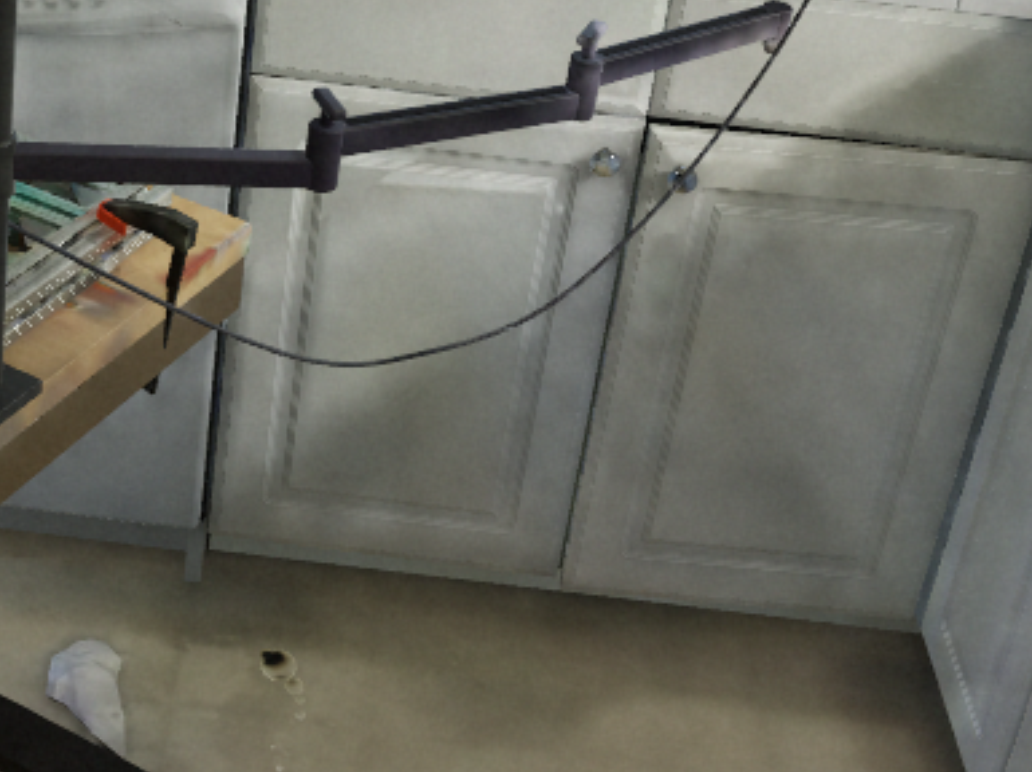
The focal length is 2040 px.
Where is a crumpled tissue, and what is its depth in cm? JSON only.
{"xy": [92, 679], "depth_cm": 229.5}
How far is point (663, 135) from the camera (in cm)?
210.2
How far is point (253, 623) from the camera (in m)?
2.422
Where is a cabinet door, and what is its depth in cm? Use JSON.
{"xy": [837, 376], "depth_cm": 222.8}
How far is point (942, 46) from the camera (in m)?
2.049
